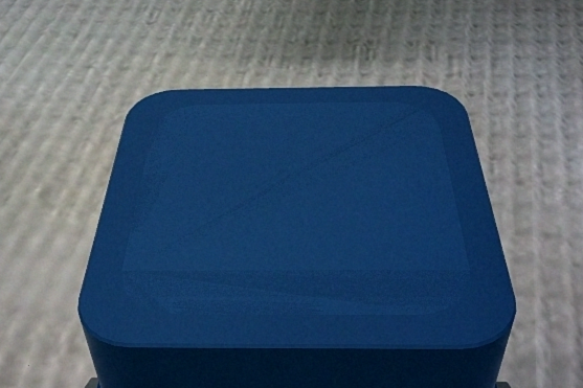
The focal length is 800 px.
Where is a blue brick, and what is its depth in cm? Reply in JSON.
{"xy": [303, 248], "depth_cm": 11.6}
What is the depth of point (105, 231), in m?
0.12
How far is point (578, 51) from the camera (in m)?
0.30
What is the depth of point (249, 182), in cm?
12.8
